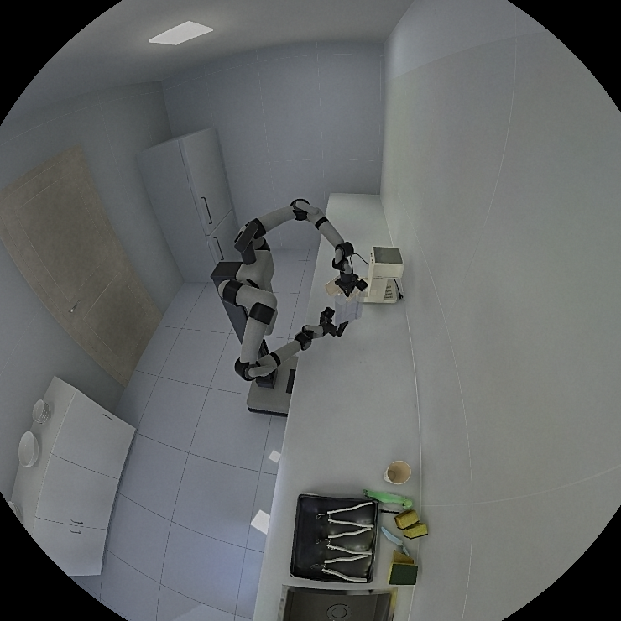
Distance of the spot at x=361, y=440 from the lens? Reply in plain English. It's about 36.3 inches away.
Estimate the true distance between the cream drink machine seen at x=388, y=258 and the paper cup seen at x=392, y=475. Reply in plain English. Around 40.8 inches.
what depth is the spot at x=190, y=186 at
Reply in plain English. I'd say 78.7 inches.
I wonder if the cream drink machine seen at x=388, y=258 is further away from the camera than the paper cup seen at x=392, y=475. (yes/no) Yes
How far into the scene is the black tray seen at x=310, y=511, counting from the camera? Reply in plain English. Somewhere near 28.8 inches.
